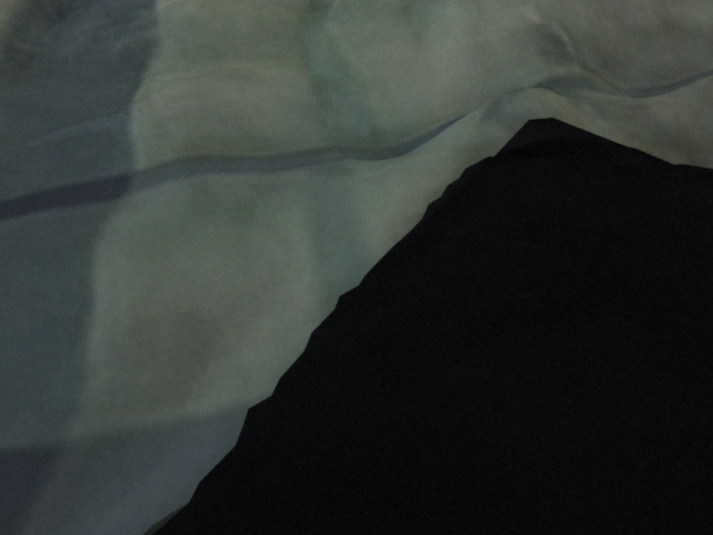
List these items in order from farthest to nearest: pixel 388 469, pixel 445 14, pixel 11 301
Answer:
1. pixel 445 14
2. pixel 11 301
3. pixel 388 469

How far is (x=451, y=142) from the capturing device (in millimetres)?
167

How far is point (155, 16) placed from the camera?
0.781 ft

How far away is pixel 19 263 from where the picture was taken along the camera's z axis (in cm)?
16.7

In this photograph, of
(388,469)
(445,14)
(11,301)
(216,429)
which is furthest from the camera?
(445,14)

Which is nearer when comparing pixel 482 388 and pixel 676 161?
pixel 482 388

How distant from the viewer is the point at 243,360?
0.475 feet

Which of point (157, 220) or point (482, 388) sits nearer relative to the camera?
point (482, 388)

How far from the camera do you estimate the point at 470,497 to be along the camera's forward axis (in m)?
0.064

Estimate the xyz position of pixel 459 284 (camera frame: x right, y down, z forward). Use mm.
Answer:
(15, 2, 97)

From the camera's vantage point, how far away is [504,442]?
0.231 feet

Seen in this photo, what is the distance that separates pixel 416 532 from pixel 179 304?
0.106 meters

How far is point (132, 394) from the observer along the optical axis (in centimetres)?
14.3

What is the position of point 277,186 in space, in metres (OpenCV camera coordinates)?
(-0.021, -0.022, 0.177)

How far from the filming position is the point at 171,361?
148mm

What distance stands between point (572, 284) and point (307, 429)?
42 millimetres

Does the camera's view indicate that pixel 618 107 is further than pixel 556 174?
Yes

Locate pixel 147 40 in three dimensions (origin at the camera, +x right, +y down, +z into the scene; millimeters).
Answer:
(-74, -81, 235)

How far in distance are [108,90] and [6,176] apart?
0.146 ft

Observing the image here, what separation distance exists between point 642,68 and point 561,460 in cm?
17.4

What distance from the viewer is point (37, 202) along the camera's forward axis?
0.602 ft

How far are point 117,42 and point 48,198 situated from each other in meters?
0.082

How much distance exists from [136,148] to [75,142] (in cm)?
2.1
